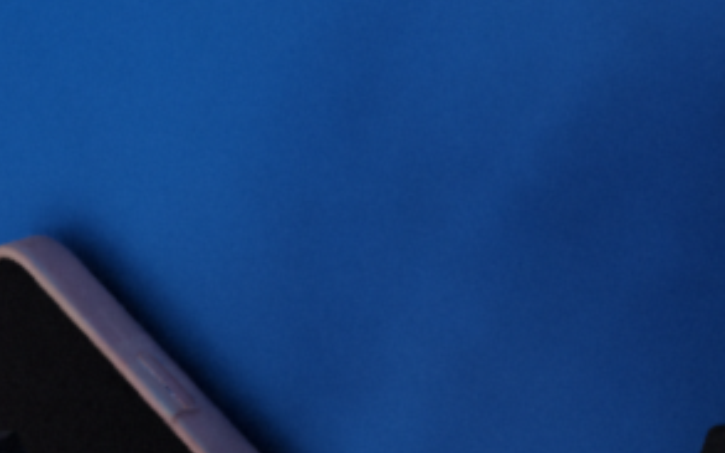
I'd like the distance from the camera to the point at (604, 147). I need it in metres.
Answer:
0.178 metres from the camera.
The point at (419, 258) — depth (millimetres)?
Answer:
Maybe 208 millimetres.
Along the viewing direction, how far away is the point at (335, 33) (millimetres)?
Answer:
210 millimetres.
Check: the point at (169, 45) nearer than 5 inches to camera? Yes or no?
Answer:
no
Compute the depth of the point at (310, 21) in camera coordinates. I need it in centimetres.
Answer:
I'd say 21.3 centimetres.
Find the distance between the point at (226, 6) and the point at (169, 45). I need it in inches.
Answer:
Roughly 0.8 inches.
